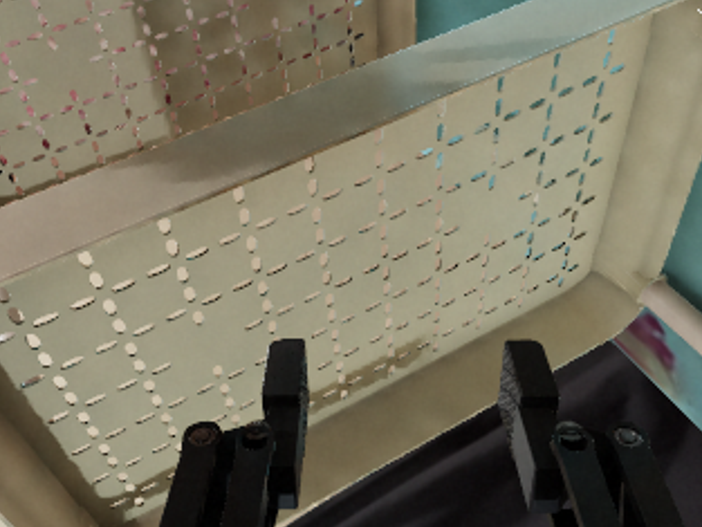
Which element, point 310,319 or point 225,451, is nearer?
point 225,451

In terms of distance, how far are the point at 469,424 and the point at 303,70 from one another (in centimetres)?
47.3

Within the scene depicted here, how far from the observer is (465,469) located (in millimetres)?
852

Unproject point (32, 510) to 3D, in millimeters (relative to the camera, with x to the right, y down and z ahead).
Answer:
(-143, 110, 336)

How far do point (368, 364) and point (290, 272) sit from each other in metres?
0.115

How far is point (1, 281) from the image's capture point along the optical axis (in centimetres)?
23.0

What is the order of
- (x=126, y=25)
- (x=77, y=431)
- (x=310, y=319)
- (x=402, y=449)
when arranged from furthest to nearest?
(x=126, y=25) > (x=402, y=449) > (x=310, y=319) > (x=77, y=431)

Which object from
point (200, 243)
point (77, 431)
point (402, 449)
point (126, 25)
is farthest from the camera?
point (126, 25)

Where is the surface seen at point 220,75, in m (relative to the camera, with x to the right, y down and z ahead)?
(-0.106, -0.153, 0.606)

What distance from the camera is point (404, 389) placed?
482 millimetres

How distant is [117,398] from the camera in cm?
35.8

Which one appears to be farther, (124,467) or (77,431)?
(124,467)

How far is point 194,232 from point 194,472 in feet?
0.623

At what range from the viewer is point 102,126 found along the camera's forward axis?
1.912 ft

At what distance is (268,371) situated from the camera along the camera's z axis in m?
0.156

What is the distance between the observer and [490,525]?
85.7 cm

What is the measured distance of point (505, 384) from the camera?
0.540 feet

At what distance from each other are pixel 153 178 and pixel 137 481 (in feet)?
0.705

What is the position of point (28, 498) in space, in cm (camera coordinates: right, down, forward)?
(-14.3, 10.4, 33.1)

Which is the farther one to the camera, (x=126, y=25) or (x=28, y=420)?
(x=126, y=25)

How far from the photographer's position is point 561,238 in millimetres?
471

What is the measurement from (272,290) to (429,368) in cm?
16.4

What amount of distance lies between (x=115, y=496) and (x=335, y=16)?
0.413 metres
